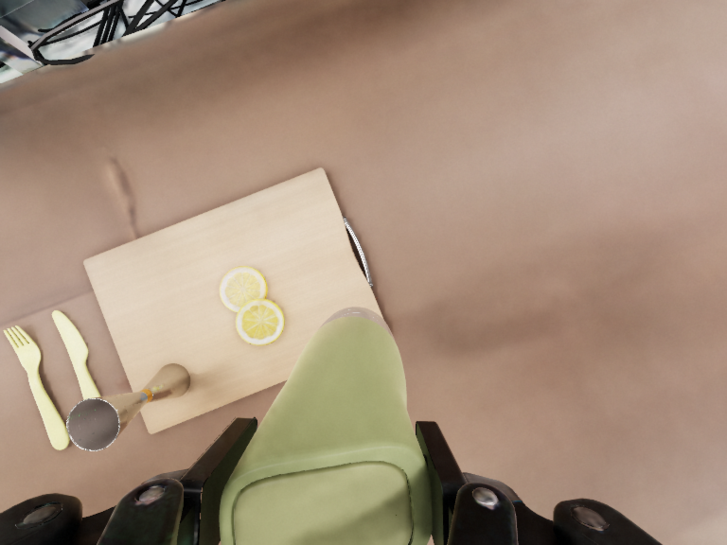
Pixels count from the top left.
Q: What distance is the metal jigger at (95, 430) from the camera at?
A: About 28.6 cm
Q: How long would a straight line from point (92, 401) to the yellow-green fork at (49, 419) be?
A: About 19.6 cm
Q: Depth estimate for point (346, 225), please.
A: About 39.6 cm
